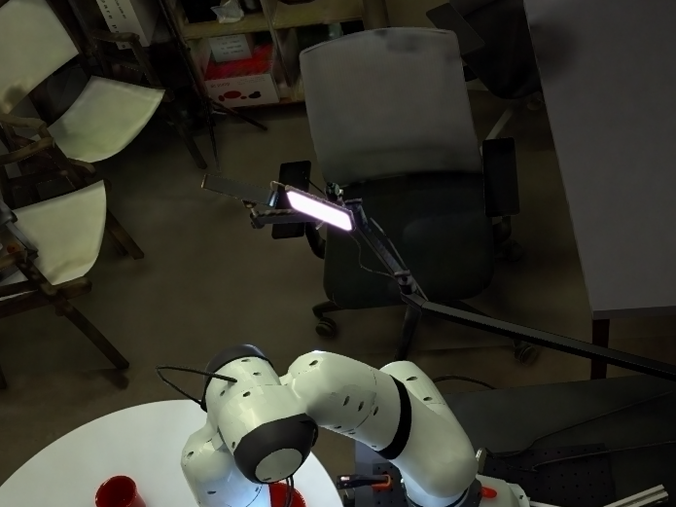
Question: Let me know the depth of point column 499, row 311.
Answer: 11.0 feet

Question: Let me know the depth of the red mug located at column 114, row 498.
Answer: 7.5 feet

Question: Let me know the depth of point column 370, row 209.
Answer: 10.3 feet

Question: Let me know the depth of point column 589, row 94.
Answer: 9.3 feet

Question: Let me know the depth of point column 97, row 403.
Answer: 11.3 feet

